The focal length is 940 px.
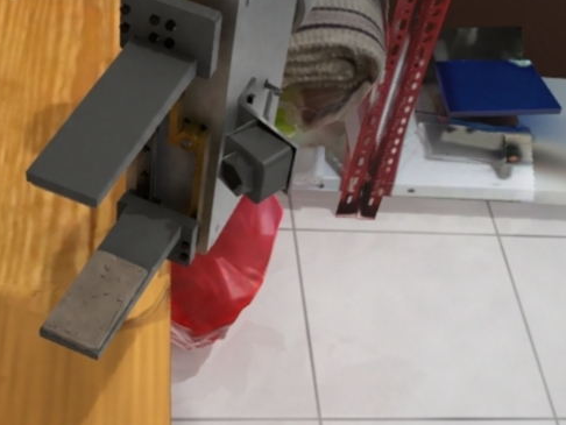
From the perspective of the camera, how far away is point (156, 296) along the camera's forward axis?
0.627 metres

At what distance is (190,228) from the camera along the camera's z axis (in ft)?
1.369

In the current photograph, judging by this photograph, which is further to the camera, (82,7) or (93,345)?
(82,7)

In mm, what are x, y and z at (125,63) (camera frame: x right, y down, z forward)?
(-57, -54, 344)

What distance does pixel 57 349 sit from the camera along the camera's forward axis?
23.11 inches

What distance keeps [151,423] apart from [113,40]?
1.198ft

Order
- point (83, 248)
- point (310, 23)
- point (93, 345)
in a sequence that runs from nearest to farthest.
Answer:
point (93, 345) → point (83, 248) → point (310, 23)

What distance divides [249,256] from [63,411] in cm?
80.2

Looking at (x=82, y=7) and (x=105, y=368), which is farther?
(x=82, y=7)

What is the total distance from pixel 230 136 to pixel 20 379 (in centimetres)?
26.8

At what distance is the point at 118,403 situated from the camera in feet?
1.865

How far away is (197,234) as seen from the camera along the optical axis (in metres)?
0.435

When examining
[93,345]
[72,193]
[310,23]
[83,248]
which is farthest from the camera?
[310,23]

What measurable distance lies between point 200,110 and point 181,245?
6.7 cm

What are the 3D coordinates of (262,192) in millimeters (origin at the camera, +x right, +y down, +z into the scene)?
(-8, -8, 385)

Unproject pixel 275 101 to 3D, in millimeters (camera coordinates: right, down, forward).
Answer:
(-4, -55, 473)

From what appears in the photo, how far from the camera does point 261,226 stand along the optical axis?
4.490 ft

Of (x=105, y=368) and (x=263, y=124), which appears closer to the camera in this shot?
(x=263, y=124)

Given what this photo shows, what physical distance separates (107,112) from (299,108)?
1145mm

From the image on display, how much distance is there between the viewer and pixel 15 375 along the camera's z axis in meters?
0.570

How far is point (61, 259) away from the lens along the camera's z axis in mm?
635

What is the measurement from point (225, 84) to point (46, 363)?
0.919ft

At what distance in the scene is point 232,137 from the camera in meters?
0.381
